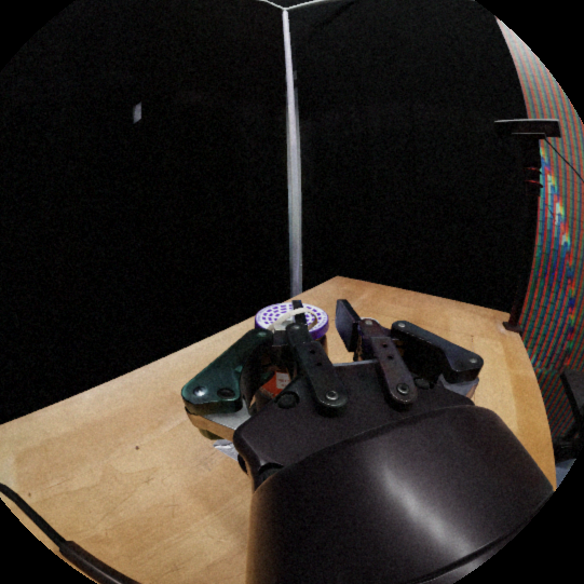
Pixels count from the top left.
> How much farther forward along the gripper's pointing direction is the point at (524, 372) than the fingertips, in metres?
0.016 m
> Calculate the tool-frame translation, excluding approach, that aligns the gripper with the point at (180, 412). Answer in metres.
Left 0.149 m, then down 0.159 m
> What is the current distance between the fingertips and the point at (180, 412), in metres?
0.220 m
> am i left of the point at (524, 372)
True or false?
True
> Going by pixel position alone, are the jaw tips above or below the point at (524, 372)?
Above
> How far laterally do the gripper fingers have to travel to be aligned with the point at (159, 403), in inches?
Left 7.3 in
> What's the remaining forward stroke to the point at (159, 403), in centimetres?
4.8 cm
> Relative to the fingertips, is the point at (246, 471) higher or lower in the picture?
Lower
